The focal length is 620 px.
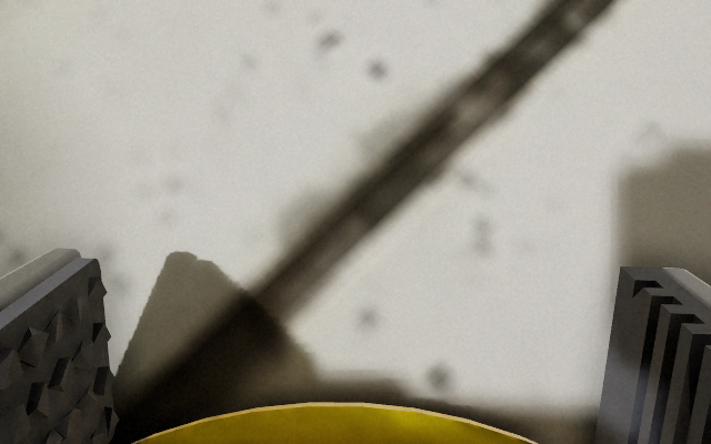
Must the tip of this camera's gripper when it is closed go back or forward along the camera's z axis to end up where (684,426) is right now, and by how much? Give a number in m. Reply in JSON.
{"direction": "back", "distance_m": 0.018}

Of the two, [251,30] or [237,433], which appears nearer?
[237,433]

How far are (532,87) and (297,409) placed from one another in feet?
0.19

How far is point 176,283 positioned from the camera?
8.3 cm

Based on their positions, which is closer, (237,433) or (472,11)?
(237,433)

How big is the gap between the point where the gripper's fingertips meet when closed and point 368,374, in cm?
1.0

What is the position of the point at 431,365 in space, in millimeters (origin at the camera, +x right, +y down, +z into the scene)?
(10, 18, 80)

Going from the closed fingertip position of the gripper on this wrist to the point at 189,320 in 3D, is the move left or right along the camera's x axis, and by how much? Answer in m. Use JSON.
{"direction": "left", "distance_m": 0.022}

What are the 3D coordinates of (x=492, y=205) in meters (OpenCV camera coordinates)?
(0.019, -0.002, 0.086)

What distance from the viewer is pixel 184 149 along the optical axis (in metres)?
0.09

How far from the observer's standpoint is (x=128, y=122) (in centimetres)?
9.1

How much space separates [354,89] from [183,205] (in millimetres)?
30

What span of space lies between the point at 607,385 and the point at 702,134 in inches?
1.69

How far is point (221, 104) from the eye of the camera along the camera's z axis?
0.301 ft

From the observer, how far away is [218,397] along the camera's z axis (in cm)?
7.9

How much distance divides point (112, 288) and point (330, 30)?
1.94 inches

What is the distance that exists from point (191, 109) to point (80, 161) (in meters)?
0.02

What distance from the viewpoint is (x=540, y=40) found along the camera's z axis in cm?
9.5

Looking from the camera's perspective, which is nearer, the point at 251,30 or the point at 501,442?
the point at 501,442

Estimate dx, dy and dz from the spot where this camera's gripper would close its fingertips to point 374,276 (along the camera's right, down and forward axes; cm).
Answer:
(0.2, -0.8, 1.3)

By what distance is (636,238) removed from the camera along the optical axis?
0.09 m

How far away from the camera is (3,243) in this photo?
86 mm

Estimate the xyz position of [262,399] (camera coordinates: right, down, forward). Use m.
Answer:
(-0.012, 0.022, 0.079)

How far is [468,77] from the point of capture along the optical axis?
0.09 m

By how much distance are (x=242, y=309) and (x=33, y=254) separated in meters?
0.03
